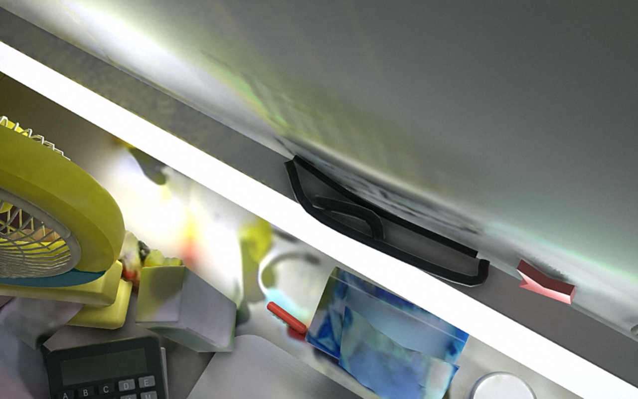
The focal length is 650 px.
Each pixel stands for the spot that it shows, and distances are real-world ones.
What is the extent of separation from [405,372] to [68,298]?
324mm

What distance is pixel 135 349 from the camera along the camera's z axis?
0.642 meters

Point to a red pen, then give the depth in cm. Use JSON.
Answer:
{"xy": [295, 325], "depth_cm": 69.1}

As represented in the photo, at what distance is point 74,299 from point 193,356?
0.146 m

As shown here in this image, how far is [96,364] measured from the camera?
25.13 inches

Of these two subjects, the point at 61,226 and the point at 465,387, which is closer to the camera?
the point at 61,226

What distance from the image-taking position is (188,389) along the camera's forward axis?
687mm

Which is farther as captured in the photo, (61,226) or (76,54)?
(76,54)

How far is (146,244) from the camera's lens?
75.0cm

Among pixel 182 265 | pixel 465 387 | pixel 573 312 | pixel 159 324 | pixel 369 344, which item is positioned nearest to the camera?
pixel 573 312

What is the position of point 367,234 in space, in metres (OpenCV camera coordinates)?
(0.038, 0.027, 0.507)

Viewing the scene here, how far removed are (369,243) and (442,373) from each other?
0.533 feet

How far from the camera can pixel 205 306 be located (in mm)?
617

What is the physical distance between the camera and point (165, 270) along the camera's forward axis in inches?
22.72

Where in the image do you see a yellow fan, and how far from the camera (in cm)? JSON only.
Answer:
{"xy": [34, 168], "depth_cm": 42.9}

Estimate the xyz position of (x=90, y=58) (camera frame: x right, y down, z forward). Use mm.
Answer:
(-206, -127, 591)

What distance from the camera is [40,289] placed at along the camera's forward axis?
0.606 m

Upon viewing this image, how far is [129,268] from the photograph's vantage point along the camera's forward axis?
70.1 centimetres

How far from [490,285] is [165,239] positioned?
0.404 meters
